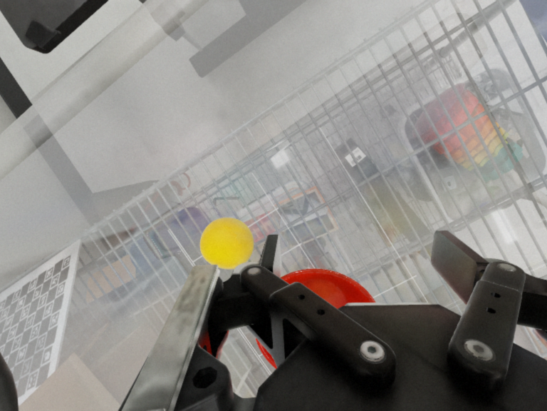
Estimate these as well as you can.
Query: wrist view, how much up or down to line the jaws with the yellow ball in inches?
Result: down by 3.2 inches
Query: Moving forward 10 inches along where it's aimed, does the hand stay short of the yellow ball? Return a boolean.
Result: false
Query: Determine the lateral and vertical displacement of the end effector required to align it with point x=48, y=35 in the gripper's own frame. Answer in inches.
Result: left by 13.4 inches; up by 6.4 inches
